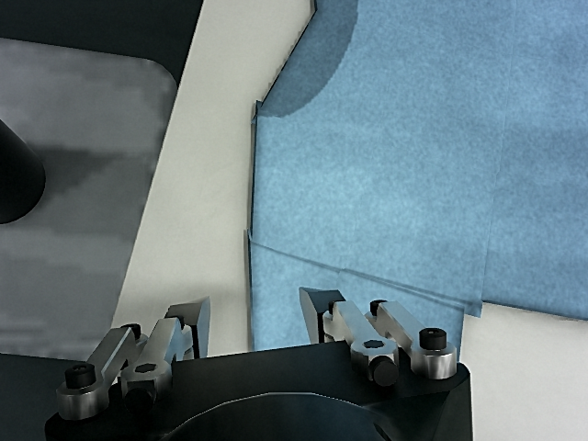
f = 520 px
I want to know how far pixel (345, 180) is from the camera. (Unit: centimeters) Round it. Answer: approx. 28 cm
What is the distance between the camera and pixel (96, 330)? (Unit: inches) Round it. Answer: approx. 29 in
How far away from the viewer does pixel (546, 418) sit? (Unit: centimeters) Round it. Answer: approx. 26 cm
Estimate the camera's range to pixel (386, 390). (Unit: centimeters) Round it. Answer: approx. 11 cm
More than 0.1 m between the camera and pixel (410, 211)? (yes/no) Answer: yes
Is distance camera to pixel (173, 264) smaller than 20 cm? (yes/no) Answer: no
